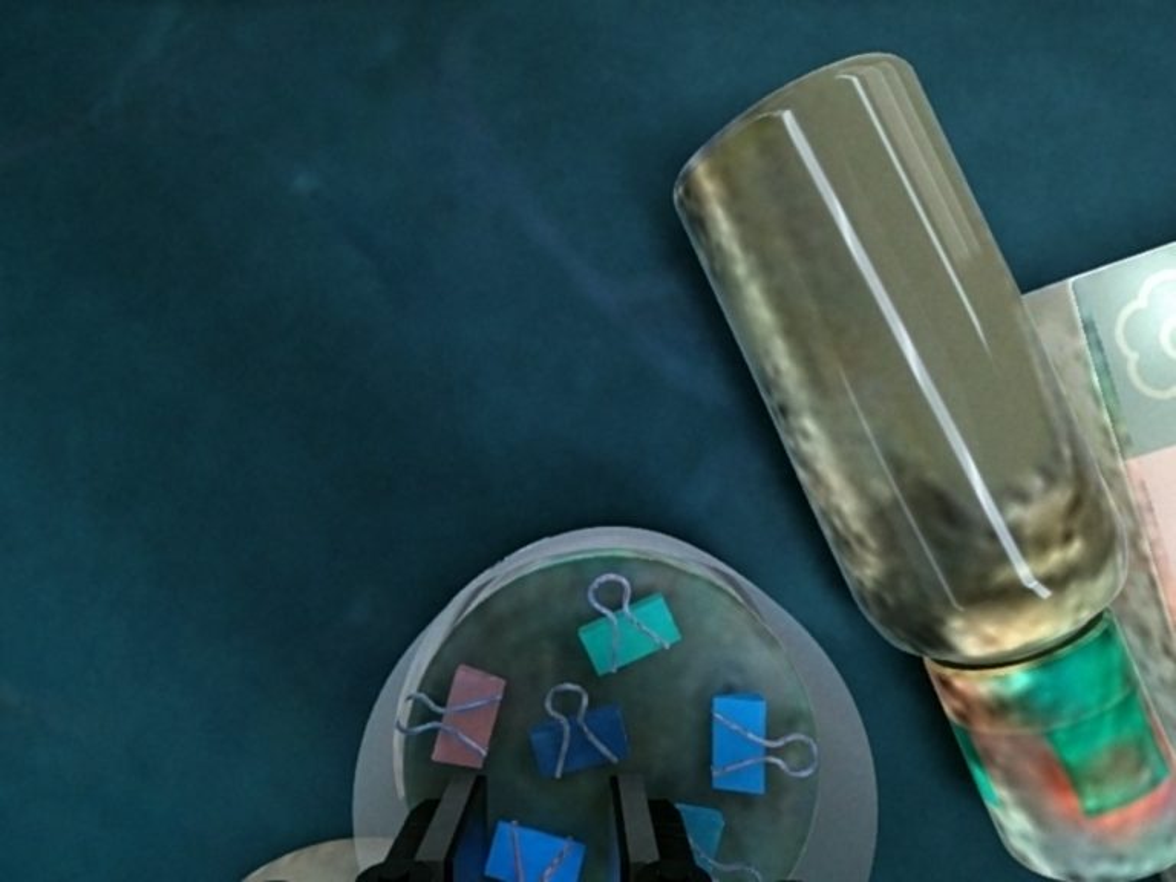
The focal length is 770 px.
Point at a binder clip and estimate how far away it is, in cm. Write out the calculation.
Position in the image: (521, 844)
Endpoints: (491, 845), (580, 870)
Apparent size = √((580 - 491)² + (870 - 845)²) = 92 px
Actual size ≈ 1.9 cm
Depth = focal length × actual size / apparent size = 770 × 1.9 / 92 = 15.9 cm
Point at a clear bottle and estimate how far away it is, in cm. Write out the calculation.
Position in the image: (841, 227)
Endpoints: (776, 92), (1031, 654)
Apparent size = √((1031 - 776)² + (654 - 92)²) = 617 px
Actual size ≈ 12.6 cm
Depth = focal length × actual size / apparent size = 770 × 12.6 / 617 = 15.7 cm
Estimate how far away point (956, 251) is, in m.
0.15
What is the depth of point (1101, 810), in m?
0.16
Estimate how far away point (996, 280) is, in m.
0.16
